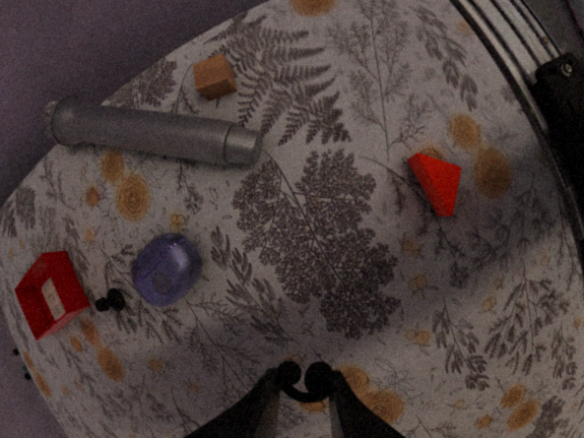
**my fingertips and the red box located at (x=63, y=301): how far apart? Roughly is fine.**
Close to 24 centimeters.

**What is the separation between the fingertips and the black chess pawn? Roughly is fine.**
20 centimeters from the fingertips.

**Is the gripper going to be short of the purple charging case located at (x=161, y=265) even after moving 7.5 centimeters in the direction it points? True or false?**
False

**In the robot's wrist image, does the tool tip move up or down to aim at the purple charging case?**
I'd say up.

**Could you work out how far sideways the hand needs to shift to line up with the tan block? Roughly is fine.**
7 centimeters left to line up with the tan block.

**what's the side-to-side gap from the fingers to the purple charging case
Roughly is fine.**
Maybe 11 centimeters left.

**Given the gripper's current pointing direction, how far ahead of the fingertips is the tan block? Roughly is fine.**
Estimated 5 centimeters.

